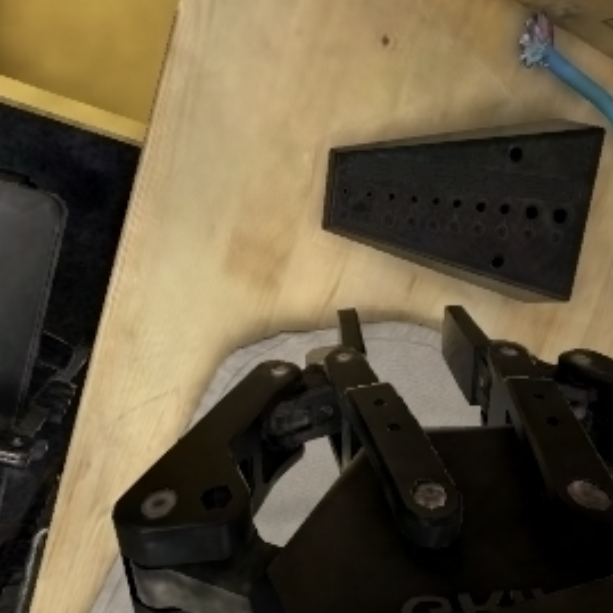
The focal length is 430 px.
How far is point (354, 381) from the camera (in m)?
0.111
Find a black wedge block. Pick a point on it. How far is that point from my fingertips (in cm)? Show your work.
Where the fingertips would meet: at (400, 330), depth: about 17.2 cm
Black wedge block: at (395, 199), depth: about 30.0 cm
Ahead = object depth - fingertip depth = 30.0 - 17.2 = 12.8 cm
Right of the fingertips: about 1.6 cm
Down from the fingertips: about -7.6 cm
Total distance = sqrt(ahead^2 + right^2 + down^2) = sqrt(12.8^2 + 1.6^2 + (-7.6)^2) = 15.0 cm
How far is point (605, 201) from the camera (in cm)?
38.4
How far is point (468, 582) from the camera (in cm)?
6.3
